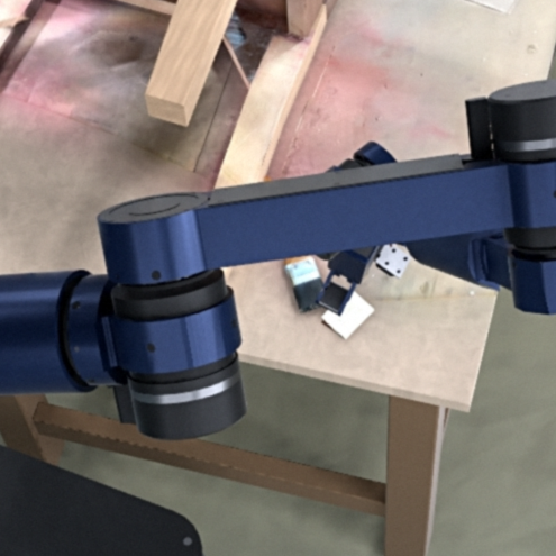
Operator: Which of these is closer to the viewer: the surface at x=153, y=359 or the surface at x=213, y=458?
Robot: Looks like the surface at x=153, y=359.
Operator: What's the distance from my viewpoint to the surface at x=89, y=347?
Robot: I'd estimate 1.155 meters.
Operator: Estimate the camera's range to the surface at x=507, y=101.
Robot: Approximately 1.091 meters.
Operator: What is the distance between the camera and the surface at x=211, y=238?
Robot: I'd say 1.126 meters.
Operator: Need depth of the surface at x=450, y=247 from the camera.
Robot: It's roughly 1.234 meters from the lens.
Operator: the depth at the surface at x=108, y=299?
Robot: Its depth is about 1.171 meters.
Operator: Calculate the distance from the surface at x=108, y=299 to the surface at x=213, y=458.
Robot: Approximately 1.424 meters.
